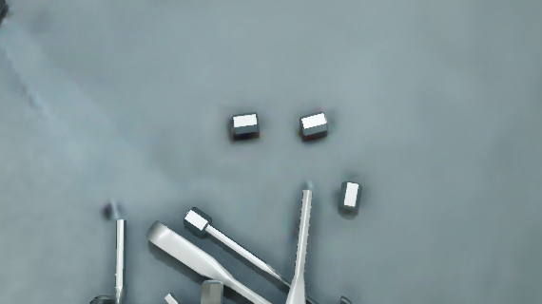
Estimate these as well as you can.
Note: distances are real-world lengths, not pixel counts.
Based on this photo, what's the distance between point <200, 228> and point <119, 250>?
Answer: 1.7 inches
Based on this photo, what's the distance between point <146, 235> and point <310, 206>?
Answer: 3.4 inches
Based on this photo, what's the distance between point <195, 229> and point <118, 252>?
Answer: 1.7 inches
Estimate depth: point <302, 300>.
Answer: 11.5 inches
